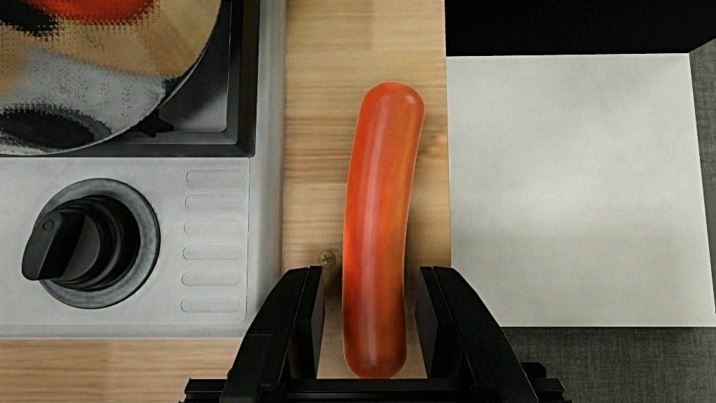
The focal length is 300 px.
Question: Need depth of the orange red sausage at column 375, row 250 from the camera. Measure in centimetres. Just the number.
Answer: 10.6

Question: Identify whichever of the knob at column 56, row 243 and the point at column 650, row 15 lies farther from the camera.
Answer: point at column 650, row 15

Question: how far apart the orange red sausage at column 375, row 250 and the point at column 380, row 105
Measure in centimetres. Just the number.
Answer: 5.1

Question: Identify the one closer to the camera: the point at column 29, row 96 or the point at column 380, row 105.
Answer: point at column 29, row 96

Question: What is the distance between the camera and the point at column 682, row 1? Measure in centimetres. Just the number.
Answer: 55.0

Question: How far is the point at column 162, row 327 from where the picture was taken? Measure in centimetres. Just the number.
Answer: 11.6

